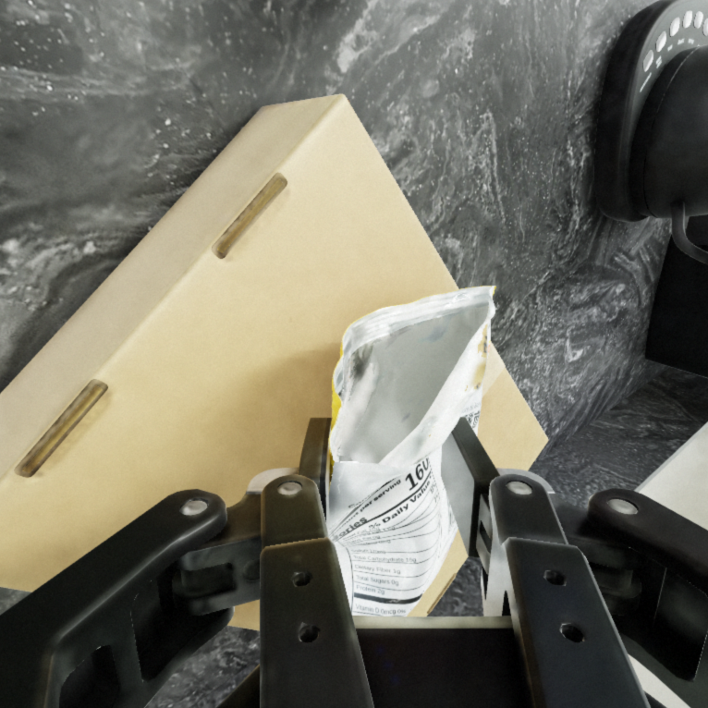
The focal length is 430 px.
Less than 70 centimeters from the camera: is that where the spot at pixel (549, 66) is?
Yes.
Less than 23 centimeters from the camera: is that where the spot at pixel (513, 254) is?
No.
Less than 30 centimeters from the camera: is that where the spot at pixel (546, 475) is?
No.
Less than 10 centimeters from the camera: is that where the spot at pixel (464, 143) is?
No.
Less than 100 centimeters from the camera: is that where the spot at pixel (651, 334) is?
Yes.
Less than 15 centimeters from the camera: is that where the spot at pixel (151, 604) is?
Yes.
